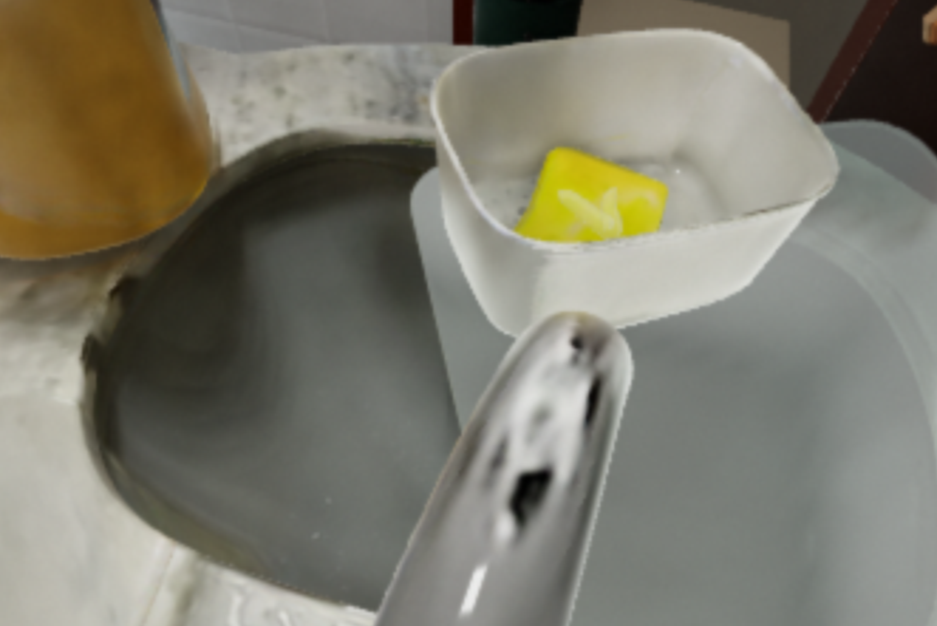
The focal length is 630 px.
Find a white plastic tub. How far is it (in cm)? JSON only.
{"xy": [717, 199], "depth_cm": 38.5}
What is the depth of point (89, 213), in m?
0.306
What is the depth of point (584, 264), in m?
0.272
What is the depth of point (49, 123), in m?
0.267
